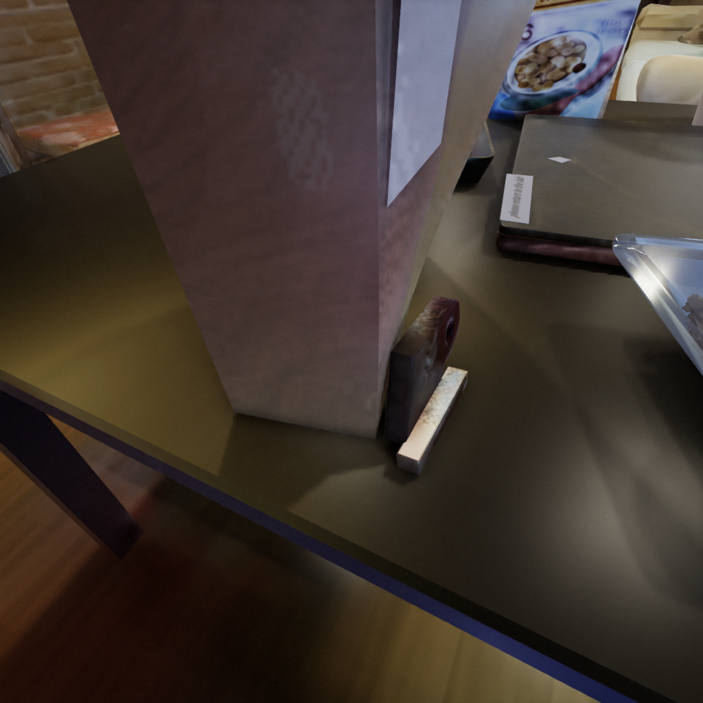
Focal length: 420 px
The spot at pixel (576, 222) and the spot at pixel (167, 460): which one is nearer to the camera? The spot at pixel (167, 460), I think.
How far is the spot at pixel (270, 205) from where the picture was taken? 0.152 m.
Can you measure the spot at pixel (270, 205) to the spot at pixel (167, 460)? It's about 0.187 m.
